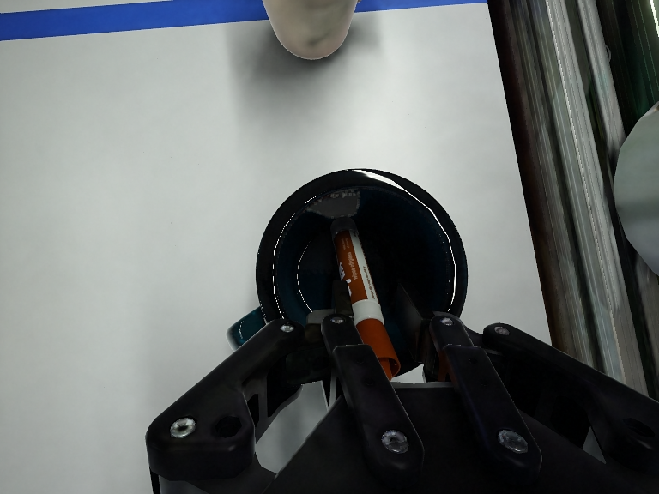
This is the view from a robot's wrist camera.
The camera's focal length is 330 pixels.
Operator: Estimate how far from the lens the point at (427, 7) is. Answer in mm.
Robot: 279 mm.
Operator: For this image, determine the depth of the point at (242, 407). Answer in mm.
Robot: Somewhere near 81 mm.
Operator: what is distance of the point at (407, 113) to the camera
Answer in mm.
Robot: The point at (407, 113) sits about 268 mm away.
Operator: From the camera, how far is the brown marker near (360, 286), in mm?
Robot: That's 173 mm.
Operator: How far is the point at (89, 225) from where the picture was taken, in mm?
Robot: It's 250 mm away.
Operator: So is the point at (350, 51) further from the camera than 500 mm, would you say? (yes/no)
Robot: no
